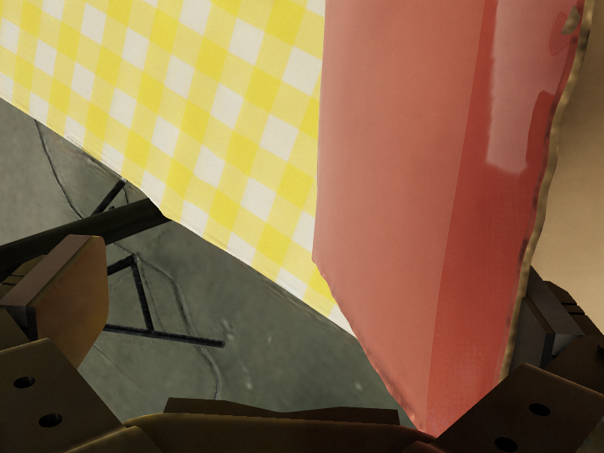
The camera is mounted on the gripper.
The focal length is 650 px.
depth to the spot at (332, 252) - 9.6 inches.
how much farther the spot at (474, 221) is than the spot at (333, 447) - 2.2 inches.
dist the spot at (70, 240) to the spot at (335, 257) - 4.7 inches.
